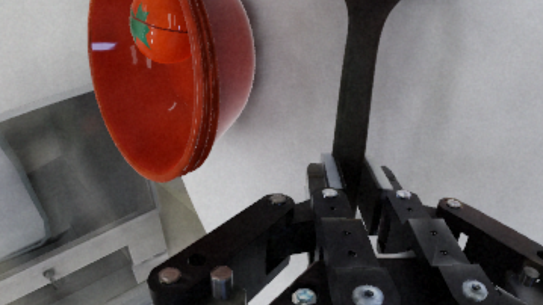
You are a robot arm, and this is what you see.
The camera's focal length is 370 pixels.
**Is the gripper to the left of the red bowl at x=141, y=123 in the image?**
no

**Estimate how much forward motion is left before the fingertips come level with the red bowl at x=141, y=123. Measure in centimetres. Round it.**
The red bowl at x=141, y=123 is 11cm ahead.

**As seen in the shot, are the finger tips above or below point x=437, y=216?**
In the shot, the finger tips are above point x=437, y=216.

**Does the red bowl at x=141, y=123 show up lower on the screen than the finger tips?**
No.

